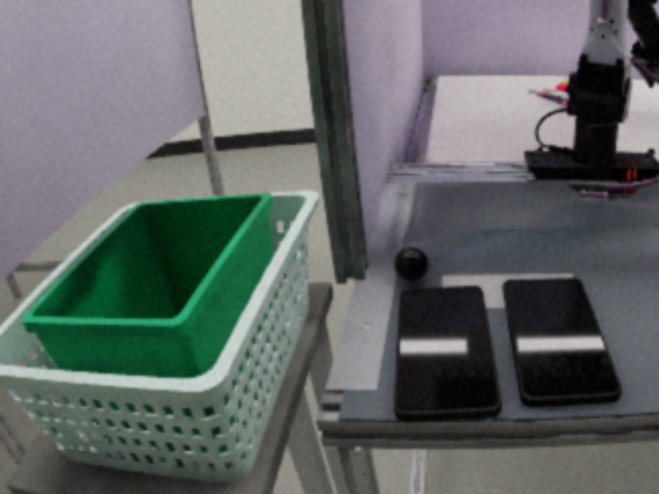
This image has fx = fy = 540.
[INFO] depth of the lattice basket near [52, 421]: 33.4 centimeters
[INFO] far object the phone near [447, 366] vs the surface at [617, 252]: the surface at [617, 252]
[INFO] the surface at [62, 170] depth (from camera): 102.4 centimeters
